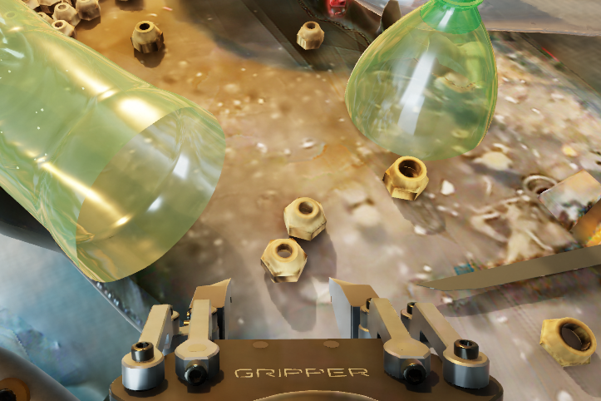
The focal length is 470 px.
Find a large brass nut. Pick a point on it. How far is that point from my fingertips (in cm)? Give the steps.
Where the fingertips would meet: pixel (278, 282), depth ≈ 22.9 cm
Large brass nut: pixel (553, 341), depth ≈ 25.6 cm
Ahead = object depth − fingertip depth = 25.6 − 22.9 = 2.7 cm
Right of the fingertips ≈ 15.1 cm
Down from the fingertips ≈ 3.8 cm
Straight-line distance = √(ahead² + right² + down²) = √(2.7² + 15.1² + 3.8²) = 15.8 cm
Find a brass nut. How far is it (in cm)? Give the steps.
Location: (298, 260)
Opposite edges: (261, 260), (306, 260)
Size in the image = 306 − 261 = 45 px
True size ≈ 2.7 cm
Distance = focal length × true size / size in the image = 470 × 2.7 / 45 = 28.2 cm
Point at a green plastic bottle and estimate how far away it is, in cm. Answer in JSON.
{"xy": [89, 116], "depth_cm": 22.4}
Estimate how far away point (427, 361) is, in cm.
11.2
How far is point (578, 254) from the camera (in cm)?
28.5
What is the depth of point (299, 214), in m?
0.29
